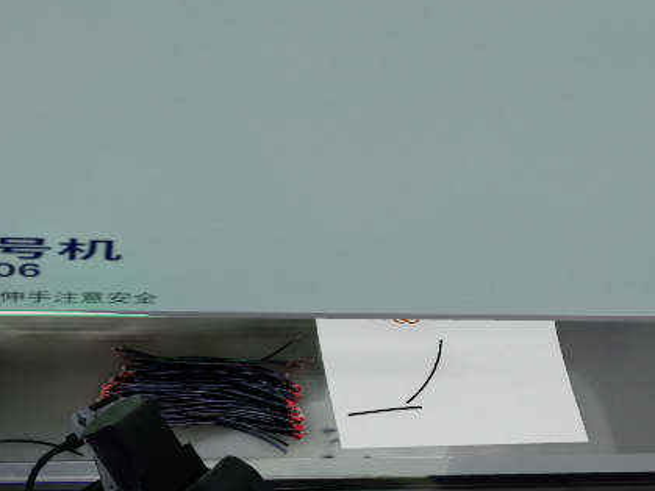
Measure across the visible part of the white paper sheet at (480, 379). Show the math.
Actual size ≈ 29.5 cm
Edges: (328, 384), (568, 377)
Apparent size = √((568 - 328)² + (384 - 377)²) = 240 px
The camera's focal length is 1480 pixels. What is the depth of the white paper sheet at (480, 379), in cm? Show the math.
Depth = focal length · actual size / apparent size = 1480 · 29.5 / 240 = 181.9 cm
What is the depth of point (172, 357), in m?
1.685
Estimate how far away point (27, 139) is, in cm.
111.7
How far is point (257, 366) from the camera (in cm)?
168.7
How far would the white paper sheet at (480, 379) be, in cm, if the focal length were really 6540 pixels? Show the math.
Depth = focal length · actual size / apparent size = 6540 · 29.5 / 240 = 803.9 cm
